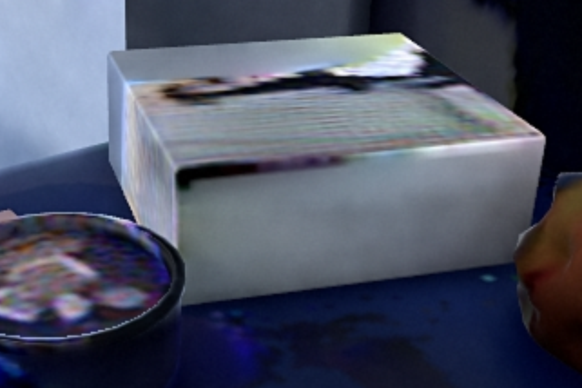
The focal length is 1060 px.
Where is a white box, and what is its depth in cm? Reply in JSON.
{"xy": [263, 193], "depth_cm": 31.4}
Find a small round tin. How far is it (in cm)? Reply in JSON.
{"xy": [19, 294], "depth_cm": 27.4}
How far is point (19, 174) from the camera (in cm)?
40.6
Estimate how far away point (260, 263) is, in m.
0.324
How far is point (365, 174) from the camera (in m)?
0.321
